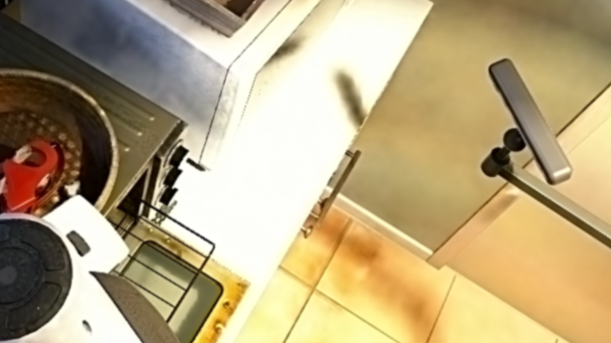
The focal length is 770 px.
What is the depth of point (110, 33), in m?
1.134
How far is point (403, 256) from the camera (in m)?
2.340
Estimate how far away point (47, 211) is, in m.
0.909
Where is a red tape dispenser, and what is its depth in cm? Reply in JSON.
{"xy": [33, 183], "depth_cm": 85.5}
